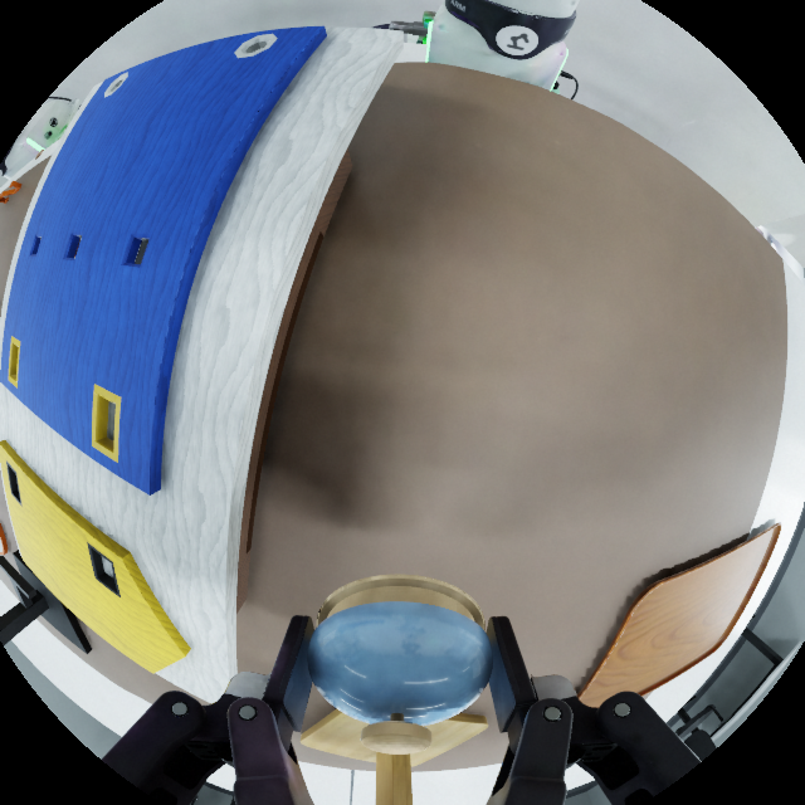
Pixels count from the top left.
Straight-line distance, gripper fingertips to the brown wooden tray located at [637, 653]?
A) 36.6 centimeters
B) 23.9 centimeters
A
